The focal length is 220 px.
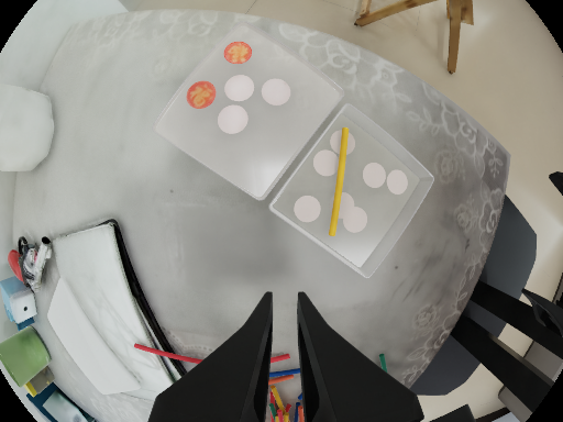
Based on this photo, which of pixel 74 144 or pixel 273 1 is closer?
pixel 74 144

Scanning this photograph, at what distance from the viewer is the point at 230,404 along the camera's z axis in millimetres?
32

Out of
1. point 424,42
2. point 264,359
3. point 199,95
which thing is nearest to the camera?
point 264,359

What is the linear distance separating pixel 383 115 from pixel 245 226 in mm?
132

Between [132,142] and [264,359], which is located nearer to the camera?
[264,359]

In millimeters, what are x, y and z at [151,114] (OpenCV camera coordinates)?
(-106, -79, 148)

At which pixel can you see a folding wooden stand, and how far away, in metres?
(452, 66), 0.523 metres

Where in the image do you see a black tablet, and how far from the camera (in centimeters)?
(155, 326), 15.8 centimeters

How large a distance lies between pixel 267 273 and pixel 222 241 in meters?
0.04

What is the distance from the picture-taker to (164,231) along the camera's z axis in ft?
0.51

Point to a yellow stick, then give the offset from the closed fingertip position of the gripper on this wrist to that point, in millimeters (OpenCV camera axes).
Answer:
[333, 226], offset (33, -34, 41)

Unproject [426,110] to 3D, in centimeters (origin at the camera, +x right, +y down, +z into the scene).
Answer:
(12.0, -8.3, 14.4)

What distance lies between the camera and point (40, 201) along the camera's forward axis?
6.19 inches

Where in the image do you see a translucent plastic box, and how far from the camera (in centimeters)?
[217, 112], 12.7 centimeters

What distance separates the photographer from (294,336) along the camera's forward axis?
161 millimetres

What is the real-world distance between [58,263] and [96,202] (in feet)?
0.31

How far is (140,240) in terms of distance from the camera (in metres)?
0.16

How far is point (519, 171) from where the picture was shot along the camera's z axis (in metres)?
0.58

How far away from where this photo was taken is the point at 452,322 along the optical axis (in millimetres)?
158

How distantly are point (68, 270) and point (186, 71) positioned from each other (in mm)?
227

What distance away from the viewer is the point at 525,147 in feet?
1.88

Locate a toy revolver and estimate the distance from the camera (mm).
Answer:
[35, 263], 142 mm
